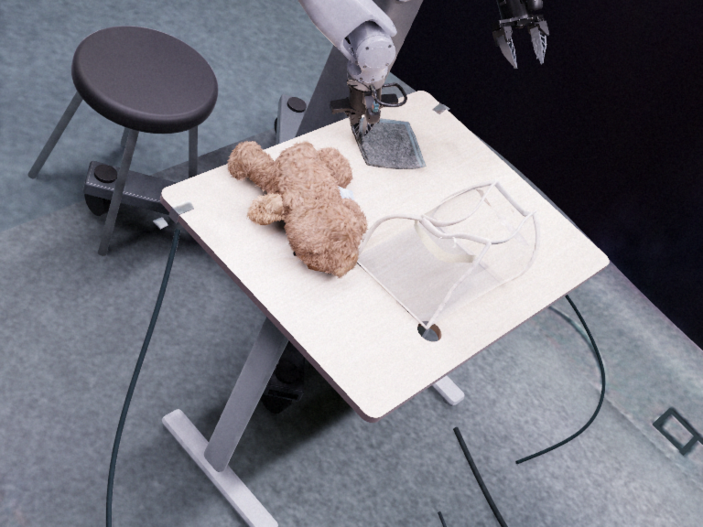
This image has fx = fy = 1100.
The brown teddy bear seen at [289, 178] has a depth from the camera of 2.04m.
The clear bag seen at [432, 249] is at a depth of 2.02m.
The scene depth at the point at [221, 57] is 3.42m.
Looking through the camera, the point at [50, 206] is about 2.76m away.
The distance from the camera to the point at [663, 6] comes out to 3.02m.
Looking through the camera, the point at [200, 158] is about 3.07m away.
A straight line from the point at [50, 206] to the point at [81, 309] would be 0.33m long.
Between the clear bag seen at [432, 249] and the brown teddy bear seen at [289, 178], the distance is 0.29m.
